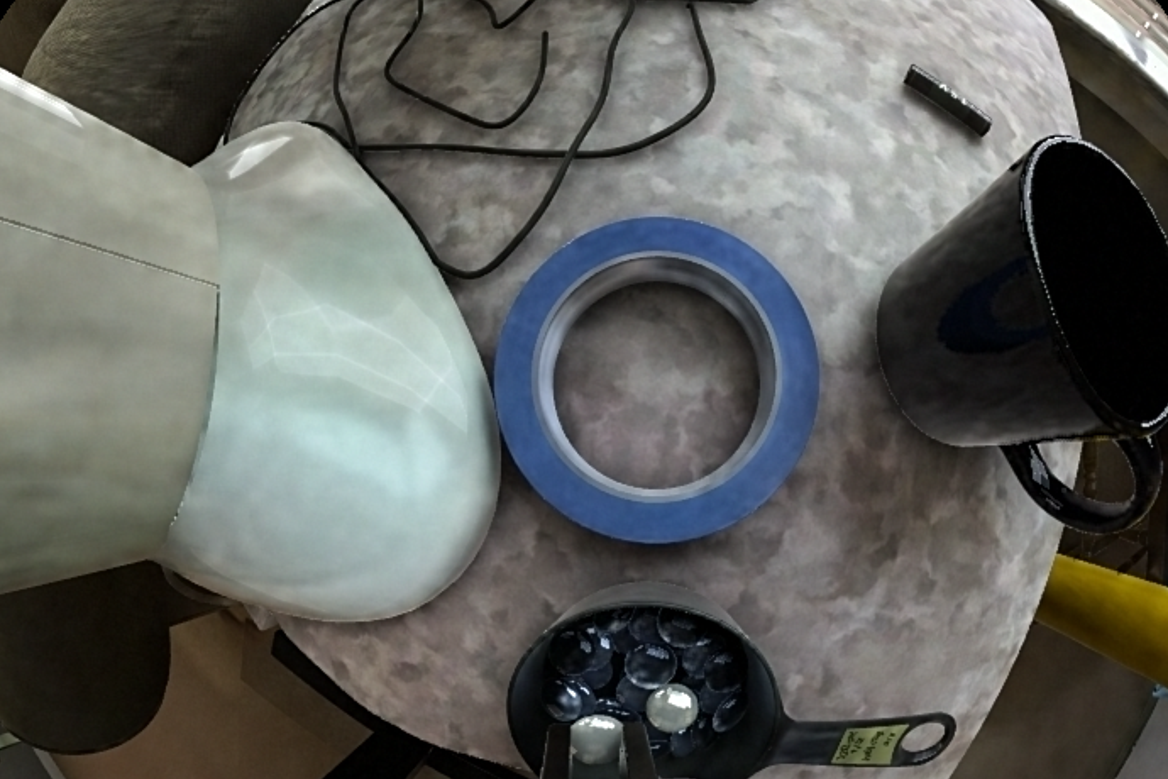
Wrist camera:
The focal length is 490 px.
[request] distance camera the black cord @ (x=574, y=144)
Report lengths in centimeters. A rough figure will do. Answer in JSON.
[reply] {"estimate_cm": 18}
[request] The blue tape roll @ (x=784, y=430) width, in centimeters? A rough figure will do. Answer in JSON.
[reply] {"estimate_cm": 11}
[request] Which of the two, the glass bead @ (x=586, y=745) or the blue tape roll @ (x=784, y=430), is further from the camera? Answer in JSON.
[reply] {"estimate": "blue tape roll"}
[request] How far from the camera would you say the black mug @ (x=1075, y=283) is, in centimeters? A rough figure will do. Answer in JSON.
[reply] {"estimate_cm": 11}
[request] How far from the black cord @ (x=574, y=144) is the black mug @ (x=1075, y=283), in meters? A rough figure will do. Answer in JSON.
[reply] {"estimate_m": 0.20}
